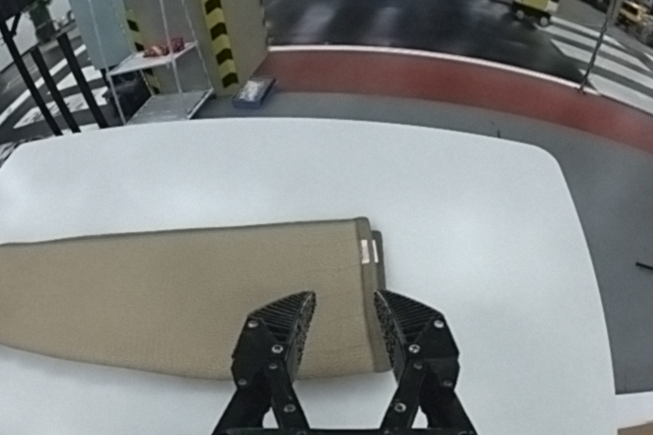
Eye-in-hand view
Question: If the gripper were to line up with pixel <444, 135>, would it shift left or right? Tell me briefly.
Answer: Right, as far as I can tell.

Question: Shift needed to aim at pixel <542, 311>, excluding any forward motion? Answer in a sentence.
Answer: Translate 0.203 meters right and 0.063 meters down.

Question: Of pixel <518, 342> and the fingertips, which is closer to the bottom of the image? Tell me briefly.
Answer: Pixel <518, 342> is closer to the bottom edge than the fingertips.

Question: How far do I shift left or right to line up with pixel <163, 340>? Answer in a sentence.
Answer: It comes to 0.172 meters left.

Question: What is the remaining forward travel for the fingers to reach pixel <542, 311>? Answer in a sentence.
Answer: Pixel <542, 311> is 0.068 meters ahead.

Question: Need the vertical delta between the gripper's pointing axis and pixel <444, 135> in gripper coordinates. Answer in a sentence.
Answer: I'd say 0.094 meters up.

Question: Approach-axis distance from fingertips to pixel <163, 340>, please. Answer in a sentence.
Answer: It's 0.038 meters.

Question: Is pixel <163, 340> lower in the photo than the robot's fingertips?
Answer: Yes.

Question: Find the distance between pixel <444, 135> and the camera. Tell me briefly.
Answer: Depth: 0.451 meters.

